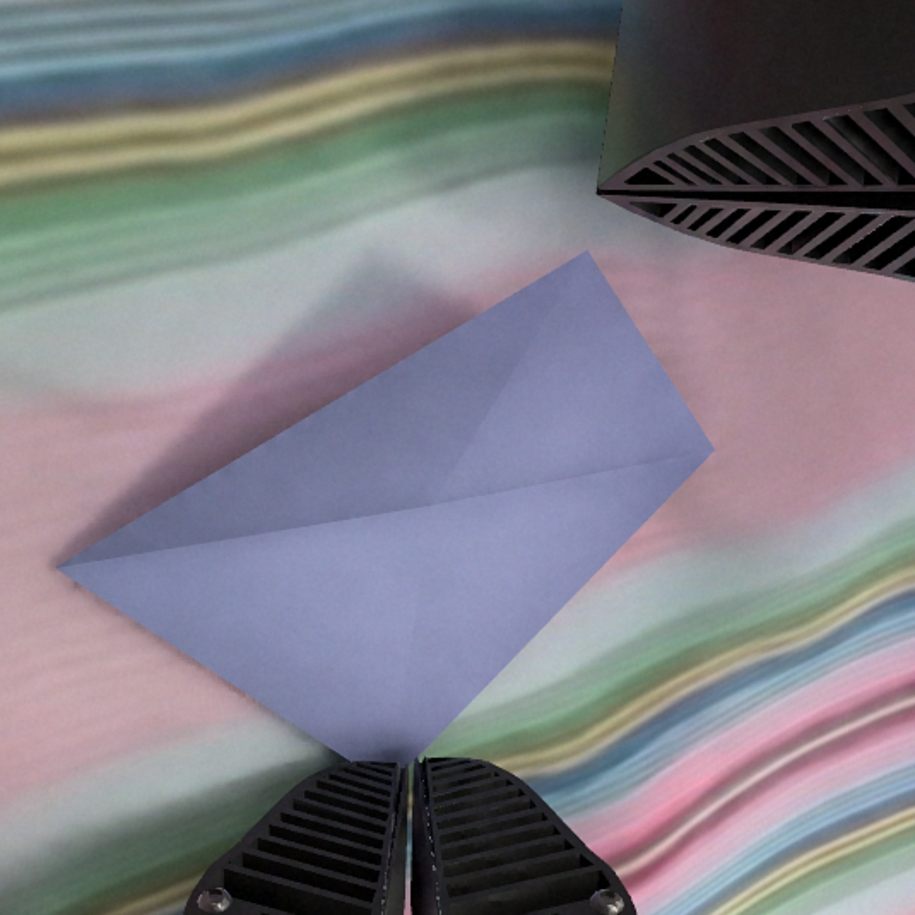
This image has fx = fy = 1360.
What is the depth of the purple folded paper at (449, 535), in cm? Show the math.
Real span ≈ 7.1 cm
Edge pixels: (217, 675), (681, 396)
Apparent span = √((681 - 217)² + (675 - 396)²) = 541 px
Distance from the camera = focal length × real span / apparent span = 1360 × 7.1 / 541 = 17.8 cm
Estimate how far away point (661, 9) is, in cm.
13.9
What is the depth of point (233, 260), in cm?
15.2
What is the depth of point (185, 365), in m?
0.15
